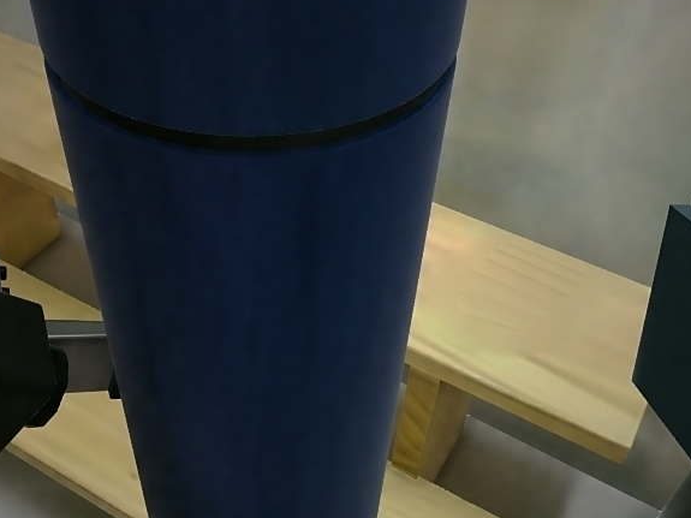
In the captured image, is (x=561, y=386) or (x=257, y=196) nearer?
(x=257, y=196)

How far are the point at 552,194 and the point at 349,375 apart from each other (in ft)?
1.145

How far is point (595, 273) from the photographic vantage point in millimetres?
411

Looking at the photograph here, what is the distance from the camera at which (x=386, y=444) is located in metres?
0.186

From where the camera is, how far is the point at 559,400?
0.353m

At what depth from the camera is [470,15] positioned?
41.9cm

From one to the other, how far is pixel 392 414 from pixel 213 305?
0.067 m

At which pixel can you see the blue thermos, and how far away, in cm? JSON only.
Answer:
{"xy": [208, 358], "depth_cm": 13.5}

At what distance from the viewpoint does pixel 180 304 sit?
12.7 cm

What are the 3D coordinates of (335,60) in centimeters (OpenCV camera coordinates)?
(-0.1, -2.4, 9.8)

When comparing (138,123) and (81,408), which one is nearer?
(138,123)

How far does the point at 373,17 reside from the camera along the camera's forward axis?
3.80 inches

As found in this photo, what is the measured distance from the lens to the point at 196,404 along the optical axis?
145 mm

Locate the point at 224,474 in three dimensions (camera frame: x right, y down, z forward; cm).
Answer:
(-2.4, 4.2, 16.0)

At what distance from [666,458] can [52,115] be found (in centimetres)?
44.4

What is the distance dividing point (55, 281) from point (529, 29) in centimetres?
39.7

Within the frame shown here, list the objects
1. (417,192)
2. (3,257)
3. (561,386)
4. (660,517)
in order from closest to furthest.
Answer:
1. (417,192)
2. (561,386)
3. (660,517)
4. (3,257)

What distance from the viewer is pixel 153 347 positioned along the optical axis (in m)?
0.139
